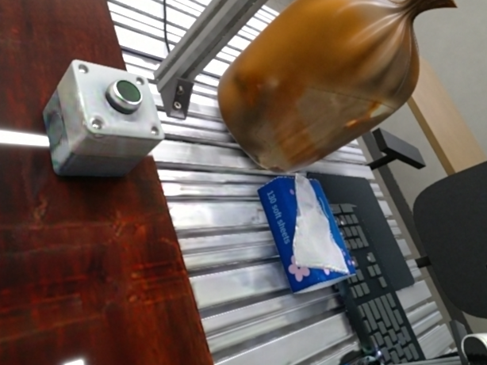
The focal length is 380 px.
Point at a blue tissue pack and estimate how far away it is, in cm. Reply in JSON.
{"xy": [311, 255], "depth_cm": 39.6}
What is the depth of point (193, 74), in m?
0.455
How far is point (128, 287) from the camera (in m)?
0.325
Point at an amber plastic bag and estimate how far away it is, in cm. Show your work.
Pixel: (305, 108)
Opposite edges: (293, 1), (383, 121)
Size in the image = sqrt((383 - 293)^2 + (121 - 1)^2) = 150 px
True size ≈ 17.5 cm
Distance = focal length * true size / size in the image = 380 * 17.5 / 150 = 44.3 cm
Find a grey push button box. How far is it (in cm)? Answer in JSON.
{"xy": [108, 142], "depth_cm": 30.4}
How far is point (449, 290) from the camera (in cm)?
119.0
